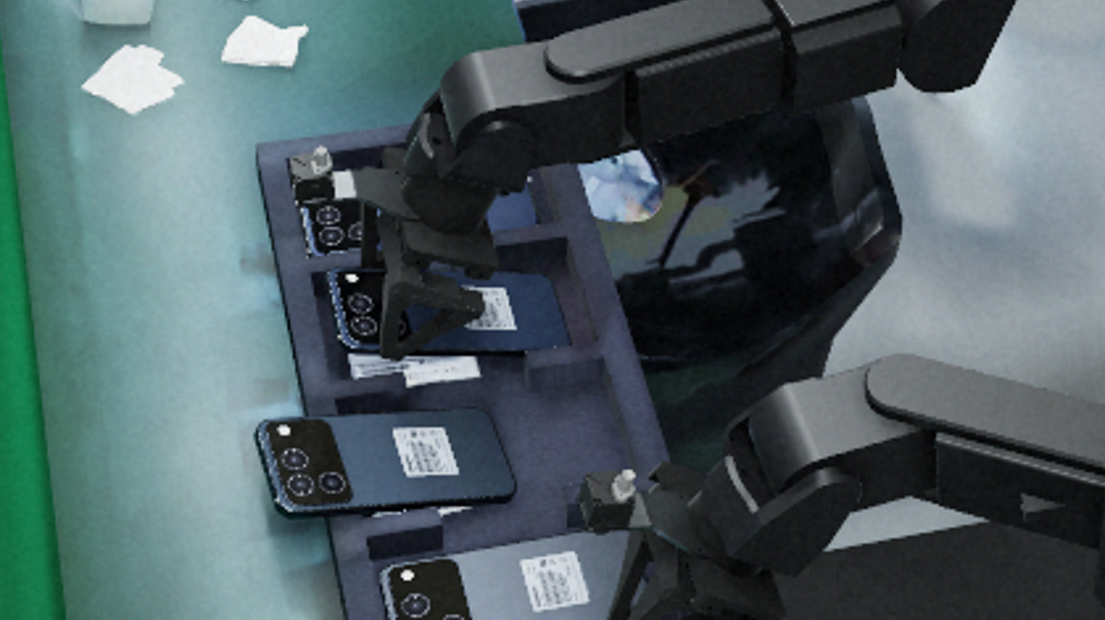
Q: What depth would a depth sensor at the camera report for the dark blue smartphone at pixel <375, 457>?
A: 5.5 feet
Q: longest dimension the dark blue smartphone at pixel <375, 457>
A: 0.5 feet
